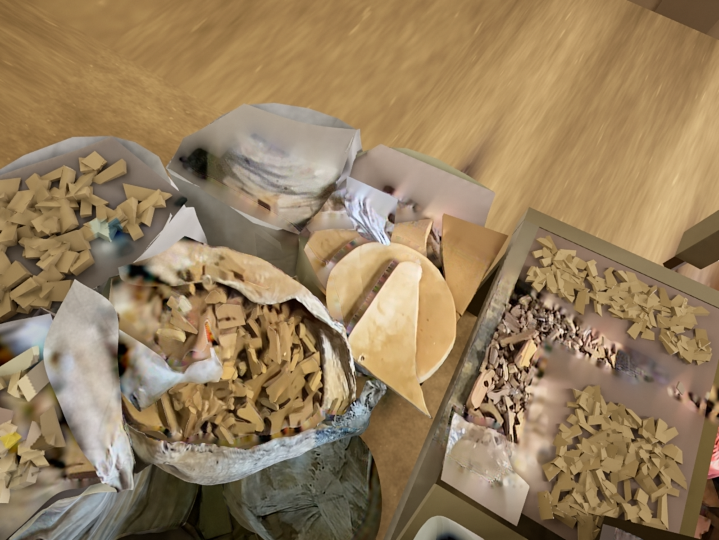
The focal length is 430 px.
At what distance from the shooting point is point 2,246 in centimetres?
58.0

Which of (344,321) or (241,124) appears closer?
(344,321)

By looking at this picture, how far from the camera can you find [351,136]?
2.649 ft

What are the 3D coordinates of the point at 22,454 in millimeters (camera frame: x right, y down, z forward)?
(-362, 198, 464)

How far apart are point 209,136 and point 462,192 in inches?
18.97

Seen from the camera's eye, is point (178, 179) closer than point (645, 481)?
No

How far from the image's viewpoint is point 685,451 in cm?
64.0

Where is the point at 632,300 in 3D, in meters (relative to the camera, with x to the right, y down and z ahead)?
(0.459, 0.051, 0.725)

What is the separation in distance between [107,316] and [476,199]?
2.142ft

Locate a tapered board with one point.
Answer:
(469, 243)

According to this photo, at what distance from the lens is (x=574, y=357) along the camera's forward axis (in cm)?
69.3

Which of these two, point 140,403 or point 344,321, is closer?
point 140,403

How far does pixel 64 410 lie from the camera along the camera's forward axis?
46.1 cm

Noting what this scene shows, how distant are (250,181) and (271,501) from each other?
0.527 m

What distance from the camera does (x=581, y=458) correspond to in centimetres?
63.0

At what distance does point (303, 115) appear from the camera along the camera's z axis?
0.816m

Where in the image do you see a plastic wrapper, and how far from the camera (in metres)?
(468, 459), 0.617 metres

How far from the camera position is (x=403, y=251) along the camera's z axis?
0.741 m
